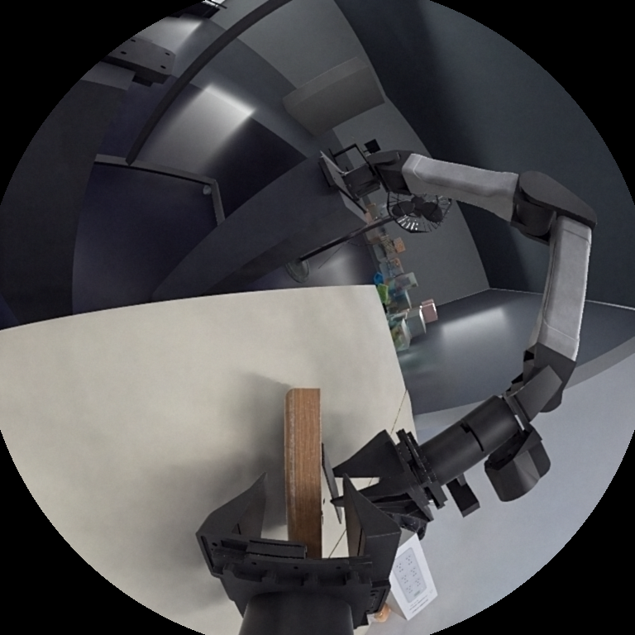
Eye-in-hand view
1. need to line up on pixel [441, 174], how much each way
right 20.9 centimeters / up 37.5 centimeters
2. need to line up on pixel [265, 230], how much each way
left 9.9 centimeters / up 35.4 centimeters
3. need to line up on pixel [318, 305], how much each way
right 1.2 centimeters / up 18.7 centimeters
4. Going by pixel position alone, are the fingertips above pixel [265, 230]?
no
